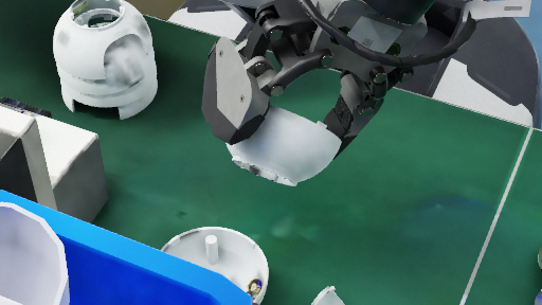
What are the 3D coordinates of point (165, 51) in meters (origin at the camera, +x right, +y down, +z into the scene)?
(-0.088, -0.084, 0.902)

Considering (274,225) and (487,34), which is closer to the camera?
(274,225)

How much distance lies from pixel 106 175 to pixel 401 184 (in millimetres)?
220

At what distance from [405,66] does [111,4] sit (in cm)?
35.1

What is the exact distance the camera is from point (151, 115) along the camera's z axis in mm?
851

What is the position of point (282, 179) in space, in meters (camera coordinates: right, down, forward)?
(0.007, 0.017, 0.688)

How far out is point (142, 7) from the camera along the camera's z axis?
224.9 centimetres

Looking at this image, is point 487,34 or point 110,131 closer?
point 110,131

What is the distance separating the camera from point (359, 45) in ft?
1.848

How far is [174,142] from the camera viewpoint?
831mm

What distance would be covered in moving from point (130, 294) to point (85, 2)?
485mm

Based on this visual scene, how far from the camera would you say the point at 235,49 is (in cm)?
62.9

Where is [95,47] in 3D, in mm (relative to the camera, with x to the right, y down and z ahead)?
(-130, -78, 801)

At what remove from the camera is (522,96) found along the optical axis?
1597 millimetres

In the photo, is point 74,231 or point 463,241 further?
point 463,241

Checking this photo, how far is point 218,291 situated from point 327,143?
0.293 meters

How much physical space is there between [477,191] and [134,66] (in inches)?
10.76

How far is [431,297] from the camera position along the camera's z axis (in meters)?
0.732

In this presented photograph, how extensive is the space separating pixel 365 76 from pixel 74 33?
0.262 meters

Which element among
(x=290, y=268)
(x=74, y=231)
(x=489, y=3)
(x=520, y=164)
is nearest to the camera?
(x=74, y=231)

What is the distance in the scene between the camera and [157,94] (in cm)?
86.7

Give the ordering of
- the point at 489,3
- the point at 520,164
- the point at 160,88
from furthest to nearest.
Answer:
the point at 160,88
the point at 520,164
the point at 489,3

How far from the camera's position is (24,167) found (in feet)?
2.164
